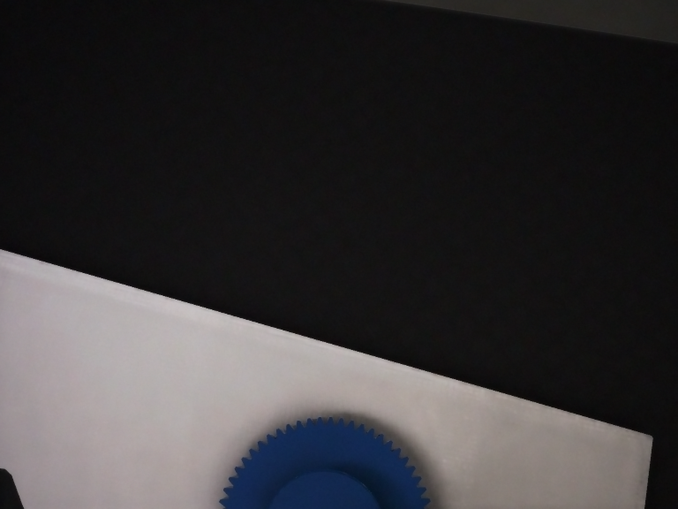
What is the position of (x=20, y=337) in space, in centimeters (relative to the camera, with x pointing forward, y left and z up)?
(19.8, 10.4, -2.7)

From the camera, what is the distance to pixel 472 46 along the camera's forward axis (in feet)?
0.79

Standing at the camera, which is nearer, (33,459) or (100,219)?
(33,459)

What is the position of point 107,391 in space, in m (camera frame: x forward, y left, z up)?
(0.192, 0.073, -0.043)

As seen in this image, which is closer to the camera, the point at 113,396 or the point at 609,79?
the point at 113,396

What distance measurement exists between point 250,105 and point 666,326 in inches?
6.62

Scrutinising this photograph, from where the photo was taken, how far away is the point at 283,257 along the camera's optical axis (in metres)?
0.21

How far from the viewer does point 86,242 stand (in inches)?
8.45

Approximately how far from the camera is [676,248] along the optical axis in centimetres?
21.5

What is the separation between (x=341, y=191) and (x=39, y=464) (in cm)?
13.2

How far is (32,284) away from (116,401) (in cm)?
5.0

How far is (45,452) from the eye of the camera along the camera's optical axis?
0.613 ft

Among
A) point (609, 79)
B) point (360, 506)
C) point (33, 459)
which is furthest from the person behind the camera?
point (609, 79)

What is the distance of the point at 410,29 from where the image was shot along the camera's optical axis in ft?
0.80

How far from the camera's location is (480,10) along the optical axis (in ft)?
3.76

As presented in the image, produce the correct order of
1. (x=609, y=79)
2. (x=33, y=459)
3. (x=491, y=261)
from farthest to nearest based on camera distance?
(x=609, y=79) > (x=491, y=261) > (x=33, y=459)

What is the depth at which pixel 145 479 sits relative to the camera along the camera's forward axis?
184 mm

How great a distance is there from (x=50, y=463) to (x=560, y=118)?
0.21 meters

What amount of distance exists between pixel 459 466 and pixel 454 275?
0.06 meters

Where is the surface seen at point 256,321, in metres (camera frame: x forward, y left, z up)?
(0.206, 0.028, -0.023)

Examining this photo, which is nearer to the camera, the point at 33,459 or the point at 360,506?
the point at 360,506

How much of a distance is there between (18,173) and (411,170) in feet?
0.47

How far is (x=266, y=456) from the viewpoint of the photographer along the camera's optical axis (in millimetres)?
177
